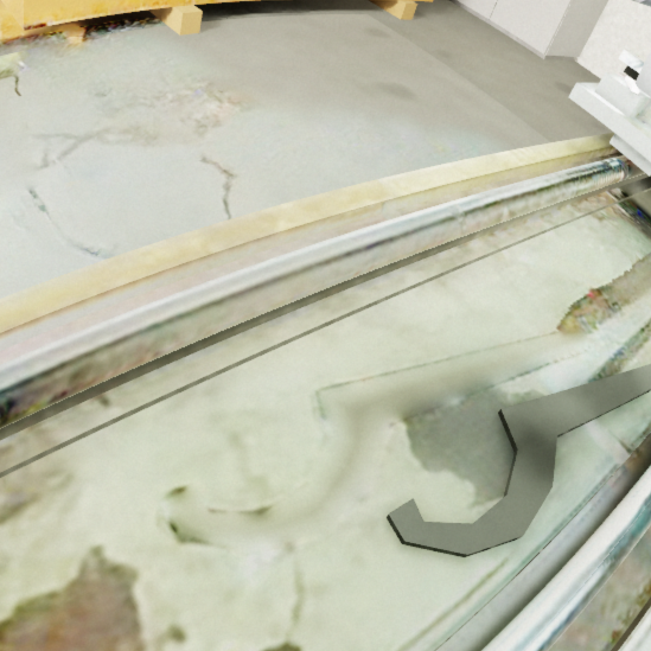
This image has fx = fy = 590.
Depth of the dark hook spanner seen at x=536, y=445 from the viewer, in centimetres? Maybe 34.1 centimeters.
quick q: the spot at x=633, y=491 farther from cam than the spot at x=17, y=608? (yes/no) Yes
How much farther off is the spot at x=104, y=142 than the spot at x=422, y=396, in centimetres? It's 121.6 centimeters farther away.
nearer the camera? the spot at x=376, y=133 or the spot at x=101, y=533 That's the spot at x=101, y=533.
